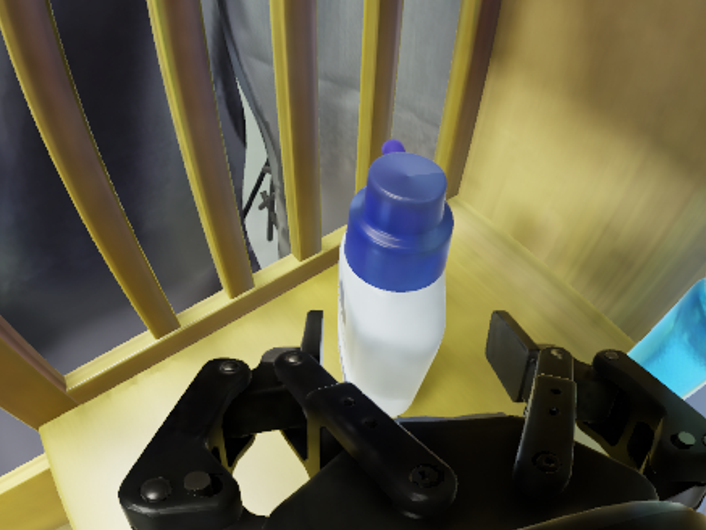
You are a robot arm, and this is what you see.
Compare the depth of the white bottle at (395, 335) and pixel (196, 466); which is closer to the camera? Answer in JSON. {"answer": "pixel (196, 466)"}
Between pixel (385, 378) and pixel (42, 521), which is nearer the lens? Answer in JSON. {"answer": "pixel (385, 378)"}
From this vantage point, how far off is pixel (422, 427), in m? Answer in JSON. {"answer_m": 0.090}
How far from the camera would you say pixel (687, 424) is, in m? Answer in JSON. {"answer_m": 0.076}
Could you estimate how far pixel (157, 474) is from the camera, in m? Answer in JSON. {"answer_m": 0.067}
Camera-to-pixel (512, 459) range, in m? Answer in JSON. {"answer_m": 0.078}
